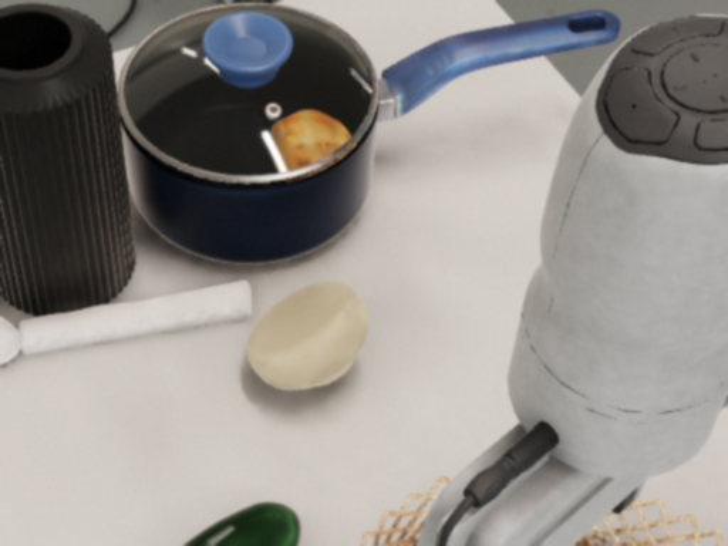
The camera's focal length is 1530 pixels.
| pixel (549, 477) z-depth | 610 mm |
| depth at pixel (56, 337) | 961 mm |
| the tan wicker basket seen at (664, 522) vs the blue saucepan seen at (279, 229) nearer | The tan wicker basket |
| 3D distance between the tan wicker basket seen at (664, 522) and the white long-handled utensil seen at (221, 303) | 316 mm |
| depth to pixel (46, 202) | 900 mm |
